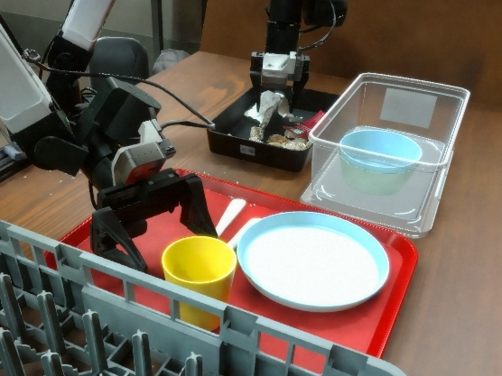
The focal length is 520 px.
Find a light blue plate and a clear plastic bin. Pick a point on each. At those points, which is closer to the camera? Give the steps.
Light blue plate: at (275, 257), depth ≈ 66.1 cm
Clear plastic bin: at (373, 106), depth ≈ 95.8 cm
Comparison: 66.1 < 95.8
Closer to the camera: light blue plate
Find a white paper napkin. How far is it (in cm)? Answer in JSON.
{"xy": [265, 105], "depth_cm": 97.1}
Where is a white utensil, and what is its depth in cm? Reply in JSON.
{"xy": [231, 214], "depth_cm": 73.4}
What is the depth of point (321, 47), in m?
1.20
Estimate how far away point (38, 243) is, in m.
0.53
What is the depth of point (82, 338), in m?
0.56
